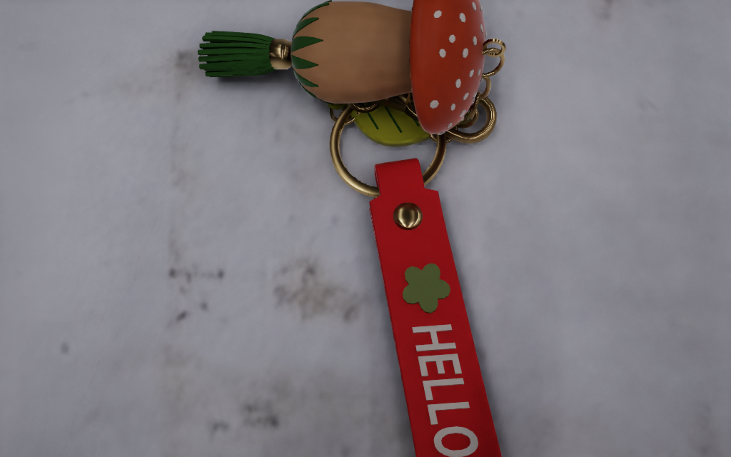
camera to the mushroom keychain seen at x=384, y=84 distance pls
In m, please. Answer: 0.156 metres
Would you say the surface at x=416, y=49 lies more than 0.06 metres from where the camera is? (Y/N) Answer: Y
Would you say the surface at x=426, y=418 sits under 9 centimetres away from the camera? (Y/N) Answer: N
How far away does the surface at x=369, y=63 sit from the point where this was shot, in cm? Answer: 15.3 centimetres
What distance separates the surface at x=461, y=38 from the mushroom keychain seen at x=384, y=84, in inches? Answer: 0.9 inches
